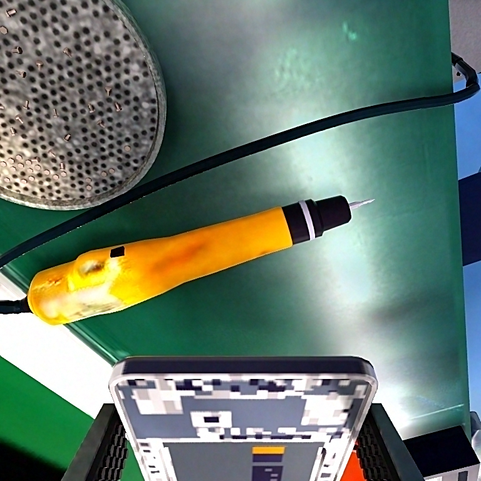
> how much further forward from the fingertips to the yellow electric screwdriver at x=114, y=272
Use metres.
0.099
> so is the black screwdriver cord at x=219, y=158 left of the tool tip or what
Yes
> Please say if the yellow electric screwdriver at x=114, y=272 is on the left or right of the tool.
left
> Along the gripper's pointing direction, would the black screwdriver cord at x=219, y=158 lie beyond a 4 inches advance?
No
